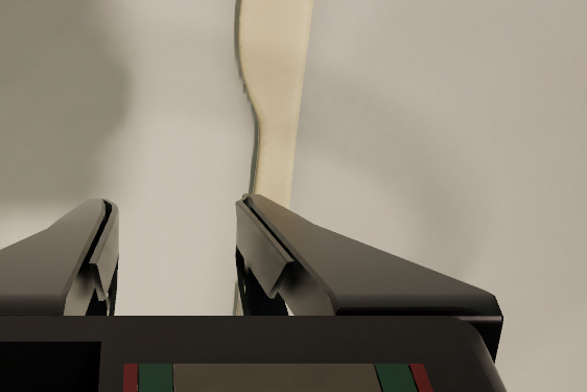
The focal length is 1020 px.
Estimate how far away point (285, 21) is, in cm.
24.3
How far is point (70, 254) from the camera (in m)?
0.148
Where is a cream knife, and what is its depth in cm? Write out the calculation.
Position in the image: (274, 60)
Endpoints: (238, 40), (306, 49)
Size in pixels = √((306 - 238)² + (49 - 40)²) = 69 px
Real size ≈ 1.7 cm
Distance = focal length · real size / size in pixels = 1020 · 1.7 / 69 = 25.1 cm
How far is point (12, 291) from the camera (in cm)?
12.7
